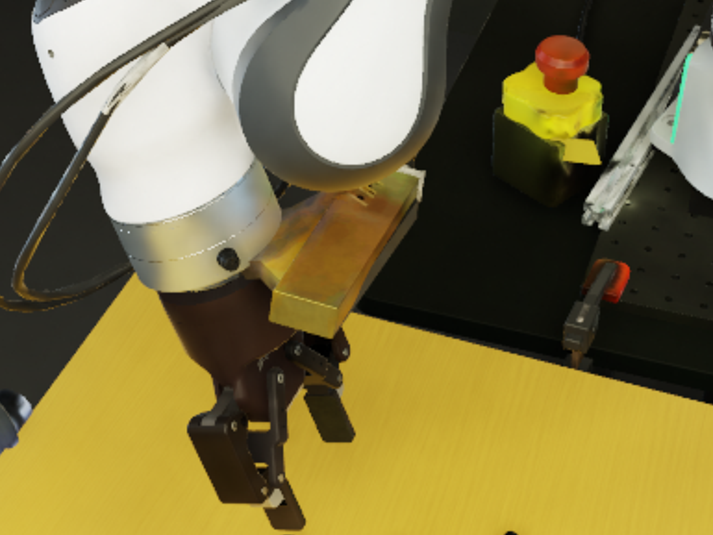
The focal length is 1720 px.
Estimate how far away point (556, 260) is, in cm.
130.4
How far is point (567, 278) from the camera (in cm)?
128.8
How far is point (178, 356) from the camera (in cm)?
124.6
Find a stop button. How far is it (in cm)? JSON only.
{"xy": [549, 99], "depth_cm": 131.5}
